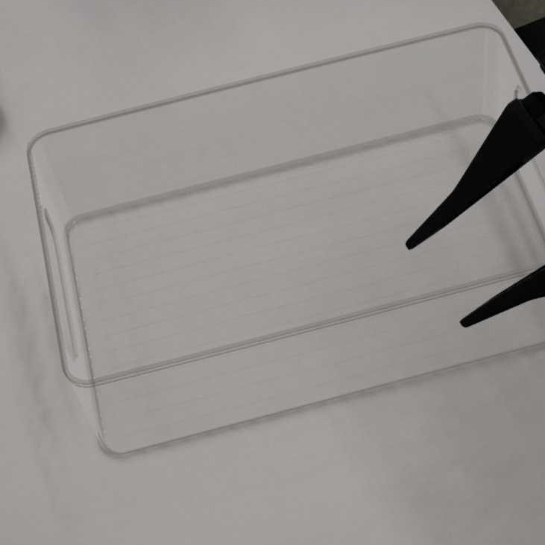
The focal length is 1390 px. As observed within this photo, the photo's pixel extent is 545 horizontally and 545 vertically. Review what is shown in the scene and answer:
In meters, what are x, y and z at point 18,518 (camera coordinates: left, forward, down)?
(0.123, 0.675, 0.119)

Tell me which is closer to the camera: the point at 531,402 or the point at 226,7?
the point at 531,402

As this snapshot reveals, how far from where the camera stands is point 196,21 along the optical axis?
850 mm

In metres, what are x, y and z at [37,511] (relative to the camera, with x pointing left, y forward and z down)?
(0.114, 0.676, 0.116)

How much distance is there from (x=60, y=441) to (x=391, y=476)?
6.55 inches

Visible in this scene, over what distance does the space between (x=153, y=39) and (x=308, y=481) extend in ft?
1.028

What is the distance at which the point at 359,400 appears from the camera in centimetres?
69.0

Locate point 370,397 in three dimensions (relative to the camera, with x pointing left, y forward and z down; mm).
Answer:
(-49, 690, 62)

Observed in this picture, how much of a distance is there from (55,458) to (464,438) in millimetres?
202

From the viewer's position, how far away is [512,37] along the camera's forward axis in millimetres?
813

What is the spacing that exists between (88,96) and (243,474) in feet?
0.884

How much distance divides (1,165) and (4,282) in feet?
0.271

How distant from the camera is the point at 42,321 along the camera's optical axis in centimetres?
73.8

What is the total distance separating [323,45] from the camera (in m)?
0.826

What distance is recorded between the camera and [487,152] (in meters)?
0.550

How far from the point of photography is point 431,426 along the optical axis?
2.222 ft

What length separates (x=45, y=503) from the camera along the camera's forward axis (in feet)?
2.225

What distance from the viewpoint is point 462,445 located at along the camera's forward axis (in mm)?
670
